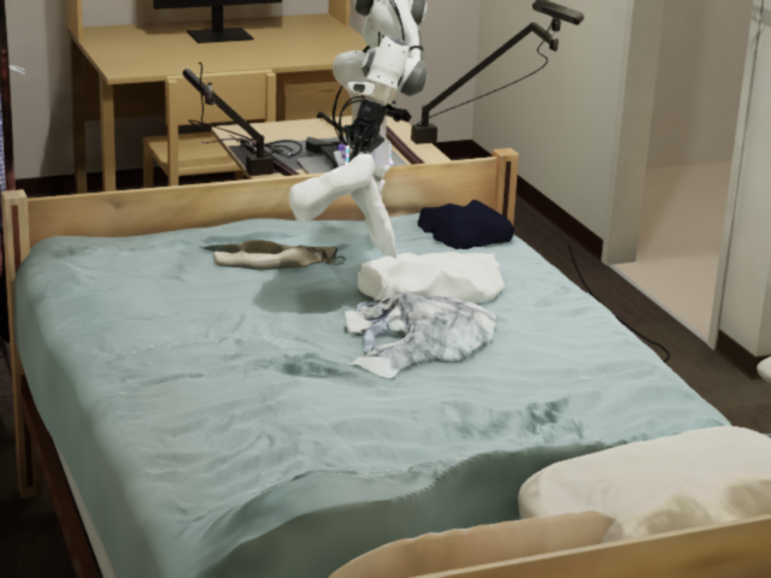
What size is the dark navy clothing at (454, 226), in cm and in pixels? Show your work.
Actual size ≈ 25.9 cm
Endpoints: (424, 231), (508, 219)
Size in the image = sqrt((508 - 424)^2 + (231 - 219)^2) = 85 px
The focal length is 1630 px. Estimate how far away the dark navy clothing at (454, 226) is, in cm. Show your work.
Distance from the camera = focal length * actual size / size in the image = 1630 * 25.9 / 85 = 496.7 cm
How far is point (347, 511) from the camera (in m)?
3.26
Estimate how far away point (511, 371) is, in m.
4.16
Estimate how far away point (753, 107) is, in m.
5.75
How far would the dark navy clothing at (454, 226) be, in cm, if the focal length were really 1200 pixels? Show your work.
Distance from the camera = focal length * actual size / size in the image = 1200 * 25.9 / 85 = 365.6 cm
